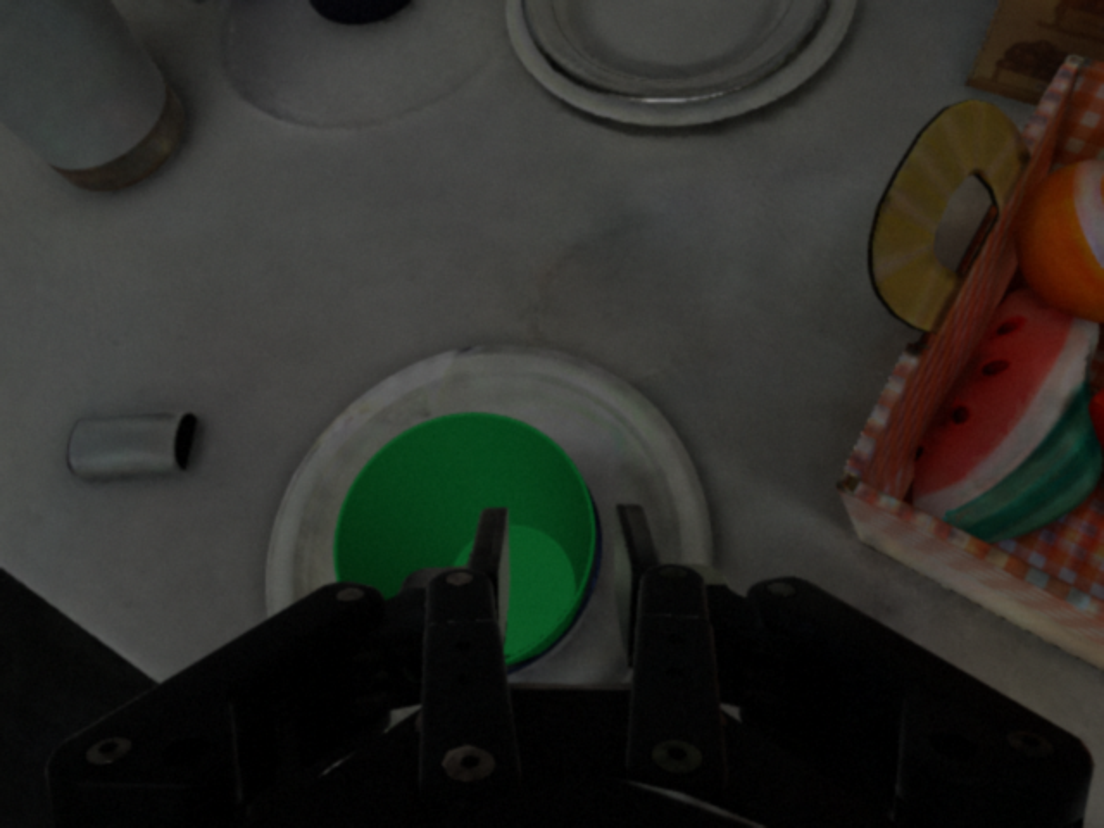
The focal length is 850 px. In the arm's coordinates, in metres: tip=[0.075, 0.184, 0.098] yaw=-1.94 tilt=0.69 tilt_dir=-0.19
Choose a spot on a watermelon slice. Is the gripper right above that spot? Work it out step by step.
Watermelon slice: pixel (999, 421)
Spot straight below the gripper: (583, 584)
Gap right in the image ≈ 0.136 m
Gap up in the image ≈ 0.060 m
Image right, in the arm's axes = (cos(yaw), sin(yaw)) = (cos(-1.94), sin(-1.94)) = (-0.361, -0.933)
Image up, in the arm's axes = (-sin(yaw), cos(yaw)) = (0.933, -0.361)
Move = gap right * image right + gap up * image up = 0.136 * (-0.361, -0.933) + 0.060 * (0.933, -0.361) = (0.007, -0.149) m
New position = tip + move = (0.075, 0.184) + (0.007, -0.149) = (0.082, 0.035) m
Distance to move = sqrt(0.007^2 + (-0.149)^2) = 0.149 m
Lined up (within 0.02 m)? 0.149 >= 0.02, so no
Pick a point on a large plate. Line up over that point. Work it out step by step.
Large plate: pixel (654, 116)
Spot straight below the gripper: (583, 584)
Gap right in the image ≈ 0.028 m
Gap up in the image ≈ 0.241 m
Image right, in the arm's axes = (cos(yaw), sin(yaw)) = (cos(-1.94), sin(-1.94)) = (-0.361, -0.933)
Image up, in the arm's axes = (-sin(yaw), cos(yaw)) = (0.933, -0.361)
Move = gap right * image right + gap up * image up = 0.028 * (-0.361, -0.933) + 0.241 * (0.933, -0.361) = (0.215, -0.113) m
New position = tip + move = (0.075, 0.184) + (0.215, -0.113) = (0.290, 0.071) m
Distance to move = sqrt(0.215^2 + (-0.113)^2) = 0.243 m
Lined up before moving (within 0.02 m)? 0.243 >= 0.02, so no
